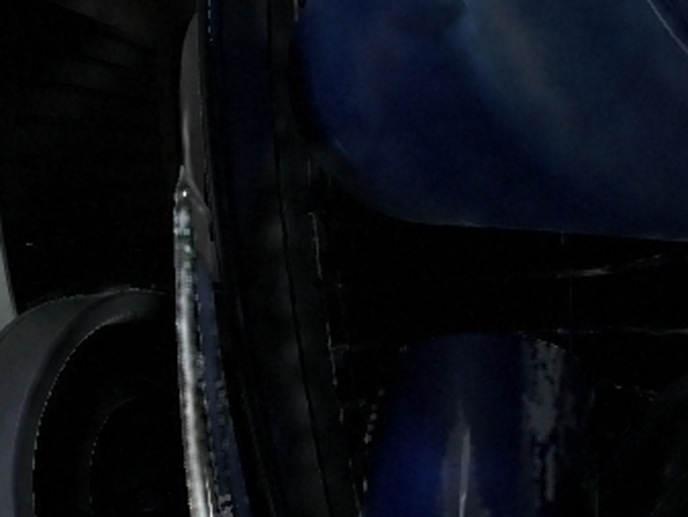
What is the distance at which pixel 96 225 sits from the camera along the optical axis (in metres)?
0.158

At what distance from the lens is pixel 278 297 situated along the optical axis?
140 millimetres

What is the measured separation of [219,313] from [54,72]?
11.6 centimetres

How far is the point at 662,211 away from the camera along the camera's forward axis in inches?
2.38

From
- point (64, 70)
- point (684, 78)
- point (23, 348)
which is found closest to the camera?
point (684, 78)

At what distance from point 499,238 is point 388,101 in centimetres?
17.0

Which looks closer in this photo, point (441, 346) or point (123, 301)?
point (123, 301)

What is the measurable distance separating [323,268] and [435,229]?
0.067 metres

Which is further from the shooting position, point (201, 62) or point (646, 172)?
point (201, 62)

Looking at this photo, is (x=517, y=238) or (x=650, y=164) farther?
(x=517, y=238)

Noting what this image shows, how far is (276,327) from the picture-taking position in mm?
136

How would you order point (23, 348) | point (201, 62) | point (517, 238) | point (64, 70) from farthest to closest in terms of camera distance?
point (517, 238), point (64, 70), point (201, 62), point (23, 348)

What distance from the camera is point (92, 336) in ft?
0.323

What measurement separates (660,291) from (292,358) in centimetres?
18.8

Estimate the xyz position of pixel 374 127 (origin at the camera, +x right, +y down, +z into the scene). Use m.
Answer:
(0.005, -0.024, 0.098)

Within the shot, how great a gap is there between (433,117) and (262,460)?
81 mm

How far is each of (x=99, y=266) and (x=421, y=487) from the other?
112 millimetres

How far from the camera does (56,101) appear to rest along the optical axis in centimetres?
13.5

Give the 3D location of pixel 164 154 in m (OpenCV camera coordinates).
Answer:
(-0.070, -0.040, 0.200)

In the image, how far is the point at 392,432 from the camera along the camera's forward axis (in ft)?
0.465

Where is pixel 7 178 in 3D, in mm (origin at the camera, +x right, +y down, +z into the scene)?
(-84, -20, 117)

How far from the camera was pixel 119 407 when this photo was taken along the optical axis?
3.93 inches

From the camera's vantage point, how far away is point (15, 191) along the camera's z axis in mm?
120
